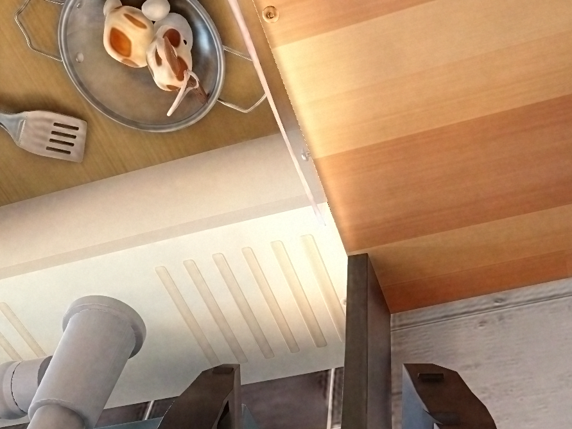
what depth is the slotted spatula located at 39,131 at
I need it in centimeters. Tell me briefly.

The slotted spatula located at 39,131 sits about 43.6 cm away.

How far does the hand need to go straight ahead to be even with the tap spout located at 58,428? I need it in centimeters. Tell me briefly.

About 12.5 cm, forward only.

pixel 505,47 relative to the jaws, all three axes please
I need it in centimeters. Tell me briefly.

To get to pixel 505,47: 7.9 cm right, 10.3 cm up and 13.0 cm forward.

which one closer to gripper, pixel 239,108 or pixel 320,58? Tell me briefly.

Should be pixel 320,58.

